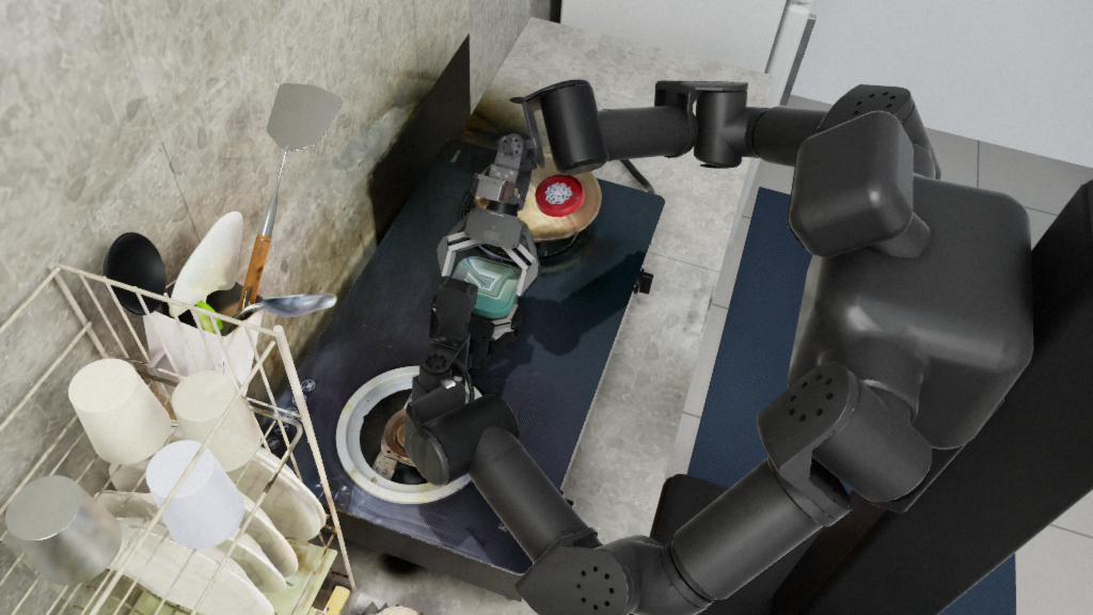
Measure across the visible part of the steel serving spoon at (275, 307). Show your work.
Physical size: about 10.7 cm
Opposite edges: (237, 311), (336, 301)
Size in pixels = sqrt((336 - 237)^2 + (311 - 301)^2) = 100 px
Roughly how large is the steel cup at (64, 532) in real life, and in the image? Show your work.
Physical size: about 10.1 cm
Opposite edges: (21, 489), (103, 571)
Size in pixels = sqrt((103 - 21)^2 + (571 - 489)^2) = 116 px
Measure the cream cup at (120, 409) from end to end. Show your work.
Physical size: about 10.5 cm
Opposite edges: (96, 360), (145, 459)
Size in pixels = sqrt((145 - 96)^2 + (459 - 360)^2) = 110 px
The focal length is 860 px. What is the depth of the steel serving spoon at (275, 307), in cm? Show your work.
Depth = focal length * physical size / size in pixels = 860 * 10.7 / 100 = 92.0 cm
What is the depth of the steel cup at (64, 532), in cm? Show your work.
Depth = focal length * physical size / size in pixels = 860 * 10.1 / 116 = 74.9 cm
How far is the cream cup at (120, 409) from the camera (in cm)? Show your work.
Depth = focal length * physical size / size in pixels = 860 * 10.5 / 110 = 82.1 cm
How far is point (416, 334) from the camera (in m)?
1.282
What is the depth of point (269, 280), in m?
1.183
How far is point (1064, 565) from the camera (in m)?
2.125
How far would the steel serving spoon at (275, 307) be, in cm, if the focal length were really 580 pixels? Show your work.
Depth = focal length * physical size / size in pixels = 580 * 10.7 / 100 = 62.1 cm
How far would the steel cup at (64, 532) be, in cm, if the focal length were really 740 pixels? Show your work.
Depth = focal length * physical size / size in pixels = 740 * 10.1 / 116 = 64.4 cm
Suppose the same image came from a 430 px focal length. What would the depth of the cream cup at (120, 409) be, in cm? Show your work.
Depth = focal length * physical size / size in pixels = 430 * 10.5 / 110 = 41.0 cm
